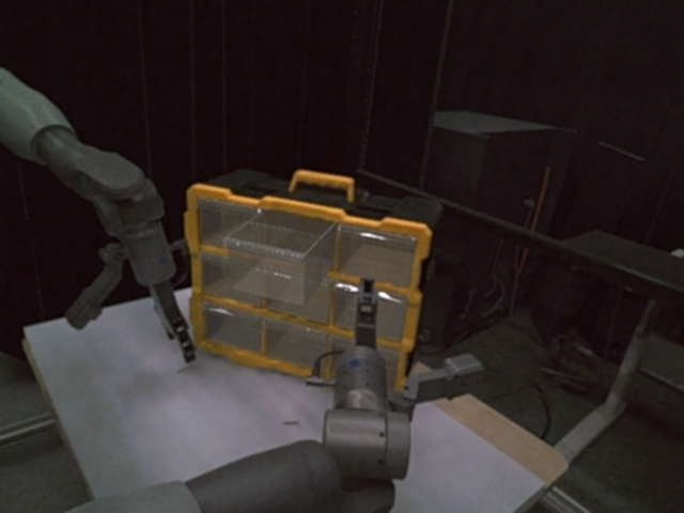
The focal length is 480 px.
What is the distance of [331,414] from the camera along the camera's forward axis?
0.440m

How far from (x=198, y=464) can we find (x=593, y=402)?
77.03 inches

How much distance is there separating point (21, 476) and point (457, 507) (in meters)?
1.464

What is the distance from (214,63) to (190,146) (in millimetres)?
336

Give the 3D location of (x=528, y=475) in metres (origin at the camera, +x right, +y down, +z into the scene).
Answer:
(0.262, 0.306, 0.679)

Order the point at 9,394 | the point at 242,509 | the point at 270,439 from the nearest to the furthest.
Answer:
the point at 242,509 → the point at 270,439 → the point at 9,394

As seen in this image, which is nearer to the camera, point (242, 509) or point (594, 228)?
point (242, 509)

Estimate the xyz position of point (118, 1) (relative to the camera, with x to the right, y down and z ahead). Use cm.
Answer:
(-74.3, -84.6, 160.7)

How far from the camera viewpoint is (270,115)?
2.169m

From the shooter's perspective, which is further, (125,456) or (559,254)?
(559,254)

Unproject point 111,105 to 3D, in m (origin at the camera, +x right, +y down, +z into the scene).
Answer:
(-0.823, -0.540, 1.730)

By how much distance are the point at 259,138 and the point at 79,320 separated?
5.324 feet

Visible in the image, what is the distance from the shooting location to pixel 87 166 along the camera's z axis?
0.657m

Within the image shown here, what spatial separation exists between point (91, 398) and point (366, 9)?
1504 mm

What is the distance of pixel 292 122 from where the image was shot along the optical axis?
2.207 meters

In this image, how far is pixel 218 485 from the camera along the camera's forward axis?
0.330 metres

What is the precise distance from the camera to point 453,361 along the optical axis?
0.553 meters

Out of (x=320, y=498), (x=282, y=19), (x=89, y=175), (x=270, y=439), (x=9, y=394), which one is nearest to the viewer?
(x=320, y=498)

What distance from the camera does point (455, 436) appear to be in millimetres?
739

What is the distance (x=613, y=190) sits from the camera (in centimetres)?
197.6

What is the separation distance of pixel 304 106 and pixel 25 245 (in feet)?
4.252

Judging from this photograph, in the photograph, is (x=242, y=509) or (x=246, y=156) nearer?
(x=242, y=509)

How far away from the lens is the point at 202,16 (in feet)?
6.030
